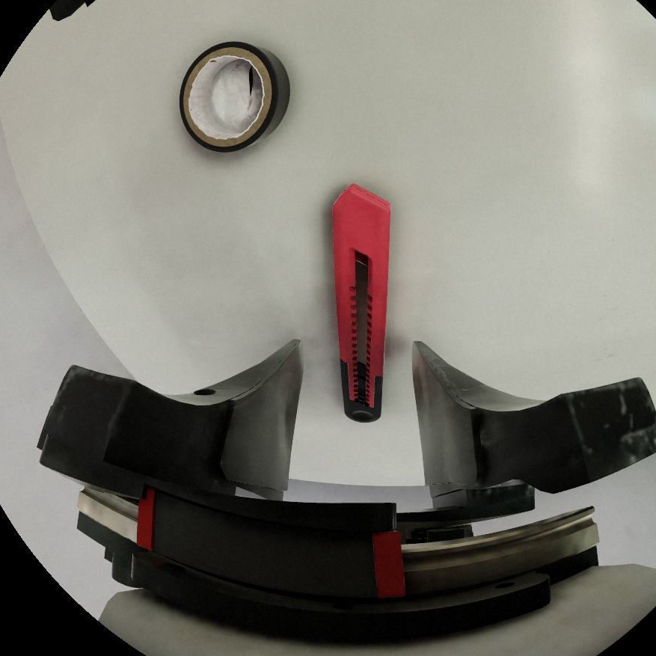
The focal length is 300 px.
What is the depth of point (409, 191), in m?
0.109
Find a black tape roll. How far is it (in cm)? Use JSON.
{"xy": [238, 80], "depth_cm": 8.2}
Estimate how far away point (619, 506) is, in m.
0.244
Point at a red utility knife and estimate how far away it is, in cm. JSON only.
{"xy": [358, 280], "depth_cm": 12.7}
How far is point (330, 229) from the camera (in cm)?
12.2
